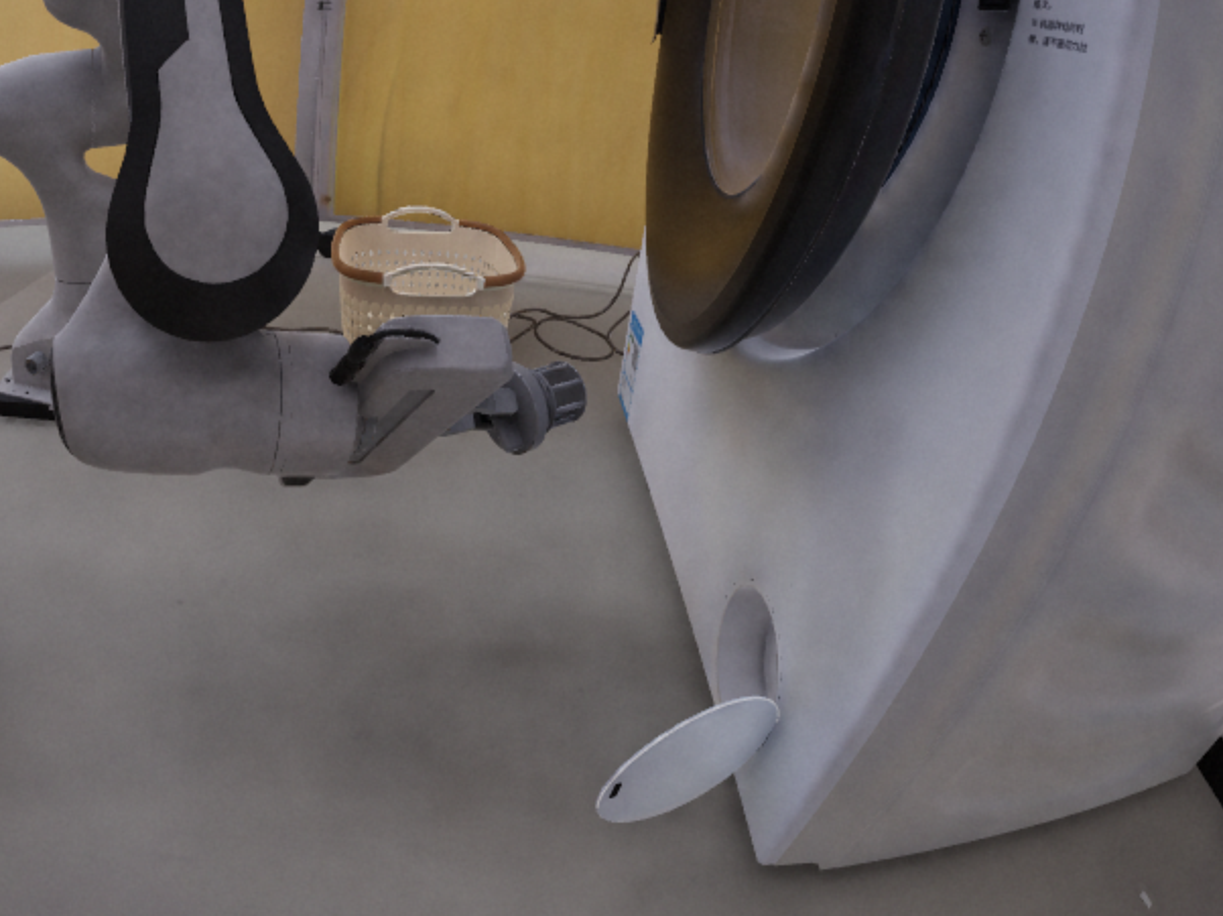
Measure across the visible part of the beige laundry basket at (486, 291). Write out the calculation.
Real size ~ 22.3 cm
Opposite edges: (339, 279), (524, 260)
Apparent size = sqrt((524 - 339)**2 + (279 - 260)**2) = 186 px
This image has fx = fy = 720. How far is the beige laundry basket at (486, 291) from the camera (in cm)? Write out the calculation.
Distance from the camera = focal length * real size / apparent size = 720 * 22.3 / 186 = 86.3 cm
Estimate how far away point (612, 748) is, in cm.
45.0
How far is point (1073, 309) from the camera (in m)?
0.18
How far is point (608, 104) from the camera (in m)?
1.15
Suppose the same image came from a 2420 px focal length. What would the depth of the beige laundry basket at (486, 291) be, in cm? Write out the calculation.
Distance from the camera = focal length * real size / apparent size = 2420 * 22.3 / 186 = 290.1 cm
